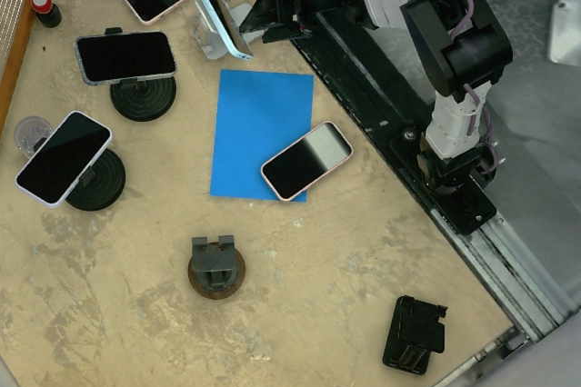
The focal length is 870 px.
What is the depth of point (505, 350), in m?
1.441
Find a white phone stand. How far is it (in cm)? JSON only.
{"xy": [202, 35], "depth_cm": 146.7}
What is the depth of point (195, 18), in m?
1.529
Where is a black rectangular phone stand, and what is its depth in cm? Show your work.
Location: (410, 332)
Edges: (408, 372), (426, 302)
Span in the image = √((426 - 408)² + (372 - 302)²) = 72 px
Actual span ≈ 11.5 cm
Distance from the camera = focal length × actual span / span in the image = 870 × 11.5 / 72 = 139.0 cm
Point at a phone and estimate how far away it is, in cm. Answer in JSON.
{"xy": [230, 33], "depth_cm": 141.8}
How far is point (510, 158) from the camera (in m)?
1.451
